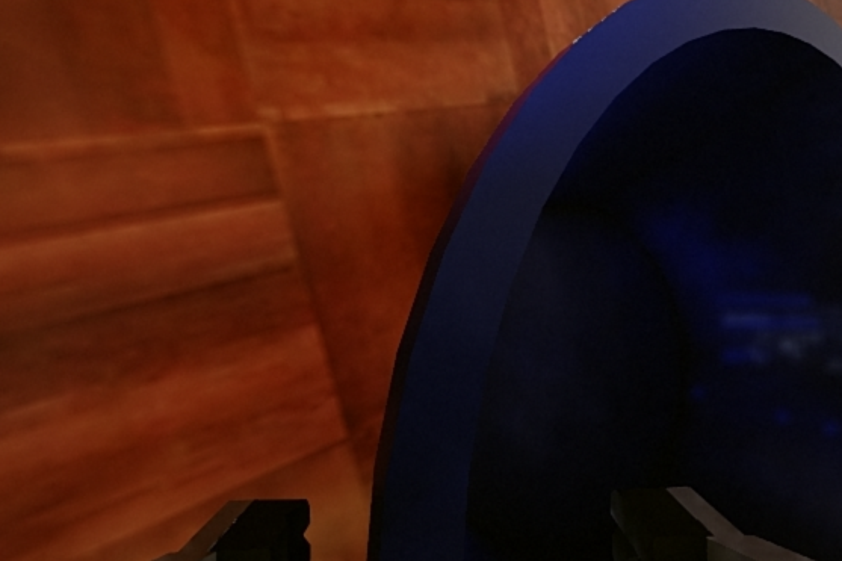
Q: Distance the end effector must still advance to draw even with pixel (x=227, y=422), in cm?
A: 6.1 cm or so.
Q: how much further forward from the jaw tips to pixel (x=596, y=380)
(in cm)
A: Looks like 13.2 cm.
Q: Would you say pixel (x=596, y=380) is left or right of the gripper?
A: Right, as far as I can tell.
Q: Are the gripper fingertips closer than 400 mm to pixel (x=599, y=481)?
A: yes
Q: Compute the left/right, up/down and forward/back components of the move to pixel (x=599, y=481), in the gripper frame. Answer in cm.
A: You'd move 7.6 cm right, 5.9 cm down and 13.2 cm forward.
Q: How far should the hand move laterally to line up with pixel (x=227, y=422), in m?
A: 0.081 m left, approximately.
